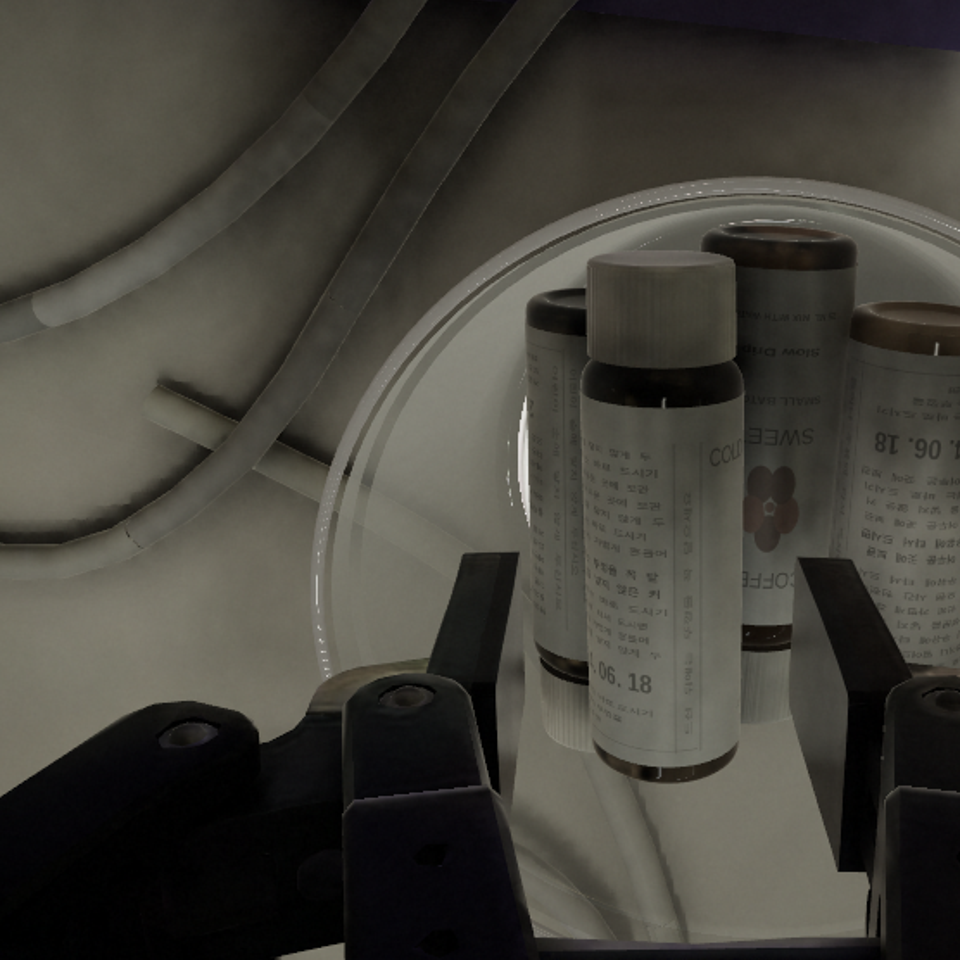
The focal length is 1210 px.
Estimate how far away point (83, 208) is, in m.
0.237
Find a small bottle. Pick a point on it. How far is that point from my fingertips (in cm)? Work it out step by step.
Where the fingertips would meet: at (653, 621), depth: about 15.8 cm
Small bottle: at (693, 475), depth: about 16.4 cm
Forward = object depth - fingertip depth = 16.4 - 15.8 = 0.6 cm
Right of the fingertips: about 0.6 cm
Down from the fingertips: about -1.9 cm
Straight-line distance = sqrt(forward^2 + right^2 + down^2) = sqrt(0.6^2 + 0.6^2 + (-1.9)^2) = 2.1 cm
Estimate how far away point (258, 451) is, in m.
0.232
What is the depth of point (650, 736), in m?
0.176
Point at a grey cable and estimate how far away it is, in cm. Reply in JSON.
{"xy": [375, 244], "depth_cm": 20.8}
